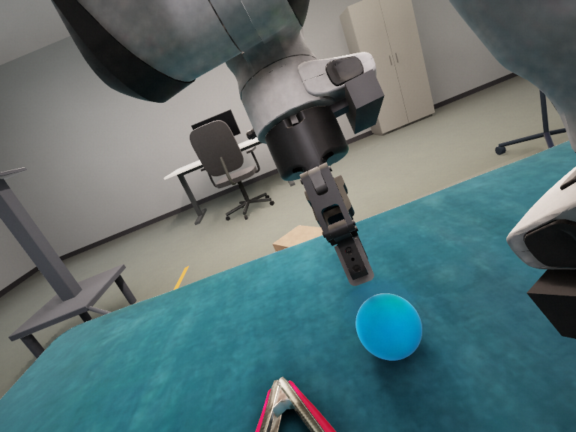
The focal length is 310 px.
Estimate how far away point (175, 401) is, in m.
0.364
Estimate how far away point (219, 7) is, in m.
0.210
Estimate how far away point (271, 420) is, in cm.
29.0
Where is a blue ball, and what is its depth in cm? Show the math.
Position in the image: (376, 326)
Opposite edges: (366, 349), (411, 304)
Size in pixels = √((411 − 366)² + (349 − 304)²) = 64 px
Actual size ≈ 6.1 cm
Depth = focal length × actual size / size in pixels = 310 × 6.1 / 64 = 29.5 cm
